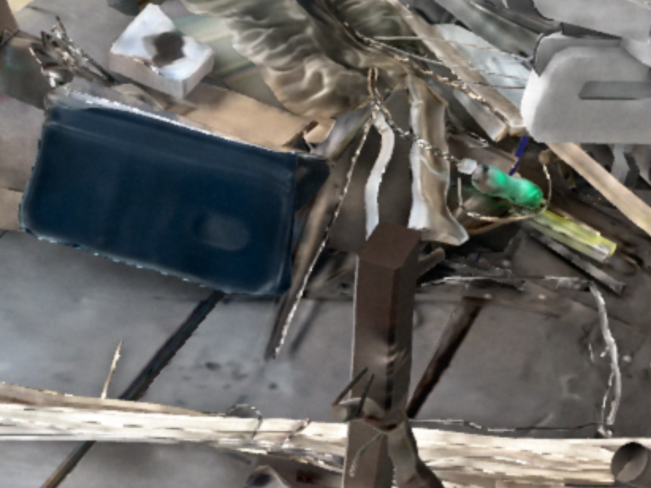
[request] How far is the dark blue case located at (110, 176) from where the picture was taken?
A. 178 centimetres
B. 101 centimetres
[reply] B
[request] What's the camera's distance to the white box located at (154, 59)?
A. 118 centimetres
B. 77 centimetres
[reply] A
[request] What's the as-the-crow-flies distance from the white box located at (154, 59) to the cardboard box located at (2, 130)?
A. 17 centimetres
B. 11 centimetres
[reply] A
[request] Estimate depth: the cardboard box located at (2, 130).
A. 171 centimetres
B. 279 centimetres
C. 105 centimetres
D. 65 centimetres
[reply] C
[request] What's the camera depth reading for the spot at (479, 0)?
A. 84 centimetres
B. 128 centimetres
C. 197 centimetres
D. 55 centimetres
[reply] B
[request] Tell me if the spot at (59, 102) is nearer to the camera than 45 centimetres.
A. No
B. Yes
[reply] A
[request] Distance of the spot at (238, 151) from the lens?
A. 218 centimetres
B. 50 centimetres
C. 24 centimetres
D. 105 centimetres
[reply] D
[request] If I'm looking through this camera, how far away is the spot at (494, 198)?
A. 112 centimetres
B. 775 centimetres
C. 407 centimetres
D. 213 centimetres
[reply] A
